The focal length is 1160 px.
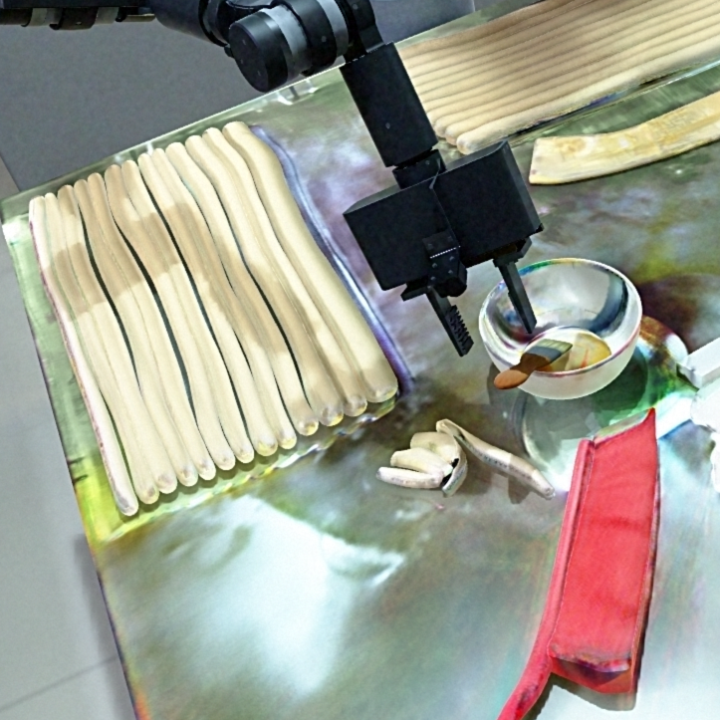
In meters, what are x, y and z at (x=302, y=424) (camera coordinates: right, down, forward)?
(-0.055, 0.062, 1.124)

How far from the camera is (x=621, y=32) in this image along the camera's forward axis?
145.4 cm

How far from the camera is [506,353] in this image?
1.123 metres

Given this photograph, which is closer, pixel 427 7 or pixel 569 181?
pixel 569 181

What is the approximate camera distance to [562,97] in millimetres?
1389

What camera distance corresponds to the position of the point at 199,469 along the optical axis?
3.652 feet

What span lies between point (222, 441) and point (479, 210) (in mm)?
367

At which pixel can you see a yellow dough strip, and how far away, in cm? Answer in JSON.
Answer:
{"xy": [710, 120], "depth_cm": 132.4}

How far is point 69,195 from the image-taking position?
145.8 centimetres

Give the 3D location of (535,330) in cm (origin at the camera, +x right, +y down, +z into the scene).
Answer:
(17.4, -3.0, 114.6)

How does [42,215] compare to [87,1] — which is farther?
[42,215]

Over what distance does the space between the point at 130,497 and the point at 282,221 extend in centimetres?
39.5

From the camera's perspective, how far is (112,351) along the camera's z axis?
4.089ft

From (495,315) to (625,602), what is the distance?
0.332 meters

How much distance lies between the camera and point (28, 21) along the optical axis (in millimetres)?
1100

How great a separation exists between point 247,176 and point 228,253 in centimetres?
13.7

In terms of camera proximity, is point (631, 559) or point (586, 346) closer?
point (631, 559)

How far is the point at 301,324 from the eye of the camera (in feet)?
4.007
